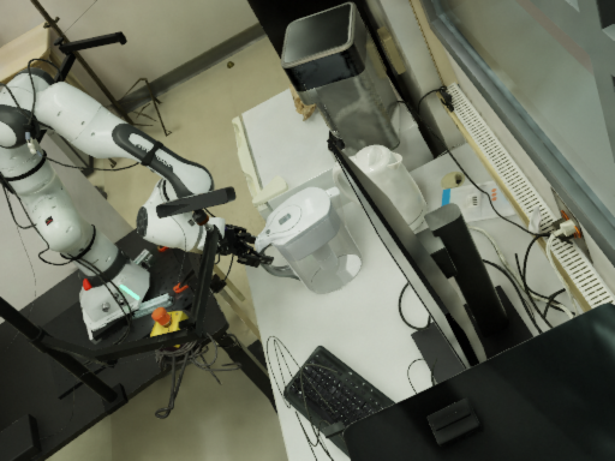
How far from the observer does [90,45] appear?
2.328 meters

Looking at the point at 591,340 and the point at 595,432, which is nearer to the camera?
the point at 595,432

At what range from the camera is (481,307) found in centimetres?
164.8

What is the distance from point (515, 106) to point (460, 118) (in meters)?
0.484

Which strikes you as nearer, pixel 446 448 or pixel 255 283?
pixel 446 448

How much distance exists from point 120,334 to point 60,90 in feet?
2.448

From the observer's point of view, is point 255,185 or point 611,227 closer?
point 611,227

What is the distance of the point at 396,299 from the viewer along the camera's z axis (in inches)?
75.62

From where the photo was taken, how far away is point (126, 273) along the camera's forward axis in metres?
2.082

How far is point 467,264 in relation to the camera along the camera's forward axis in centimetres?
155.0

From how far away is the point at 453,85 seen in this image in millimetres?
2139

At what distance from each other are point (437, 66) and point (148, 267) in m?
1.008

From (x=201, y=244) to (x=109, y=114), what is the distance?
360 mm

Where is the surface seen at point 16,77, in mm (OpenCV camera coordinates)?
(-658, -346, 1722)

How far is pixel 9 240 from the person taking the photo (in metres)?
2.526

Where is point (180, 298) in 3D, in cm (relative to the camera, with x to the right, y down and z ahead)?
(-34.9, 18.7, 209.7)

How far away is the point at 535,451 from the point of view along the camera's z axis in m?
1.014
